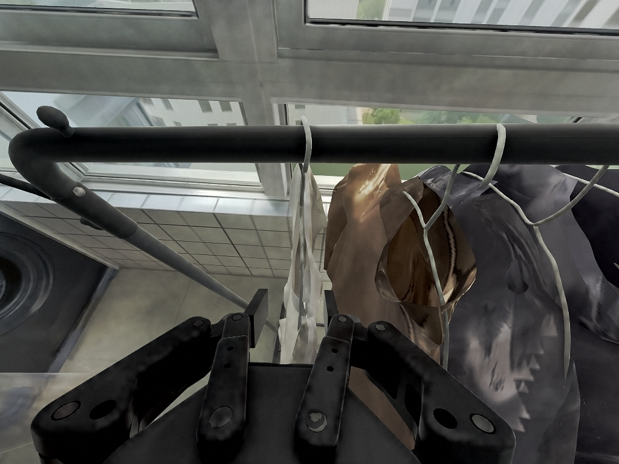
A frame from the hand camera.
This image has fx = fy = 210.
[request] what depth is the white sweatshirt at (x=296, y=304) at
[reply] 212 mm
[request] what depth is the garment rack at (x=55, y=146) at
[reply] 137 mm
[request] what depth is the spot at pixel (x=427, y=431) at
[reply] 60 mm
